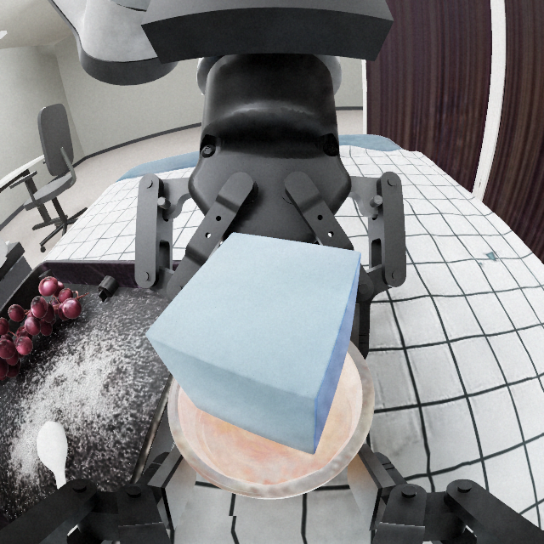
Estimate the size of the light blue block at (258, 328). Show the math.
Actual size ≈ 5.5 cm
Opposite edges: (171, 300), (345, 356)
Apparent size = √((345 − 171)² + (356 − 300)²) = 183 px
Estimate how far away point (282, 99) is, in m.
0.103
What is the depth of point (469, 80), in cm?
52.3
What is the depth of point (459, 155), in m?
0.691
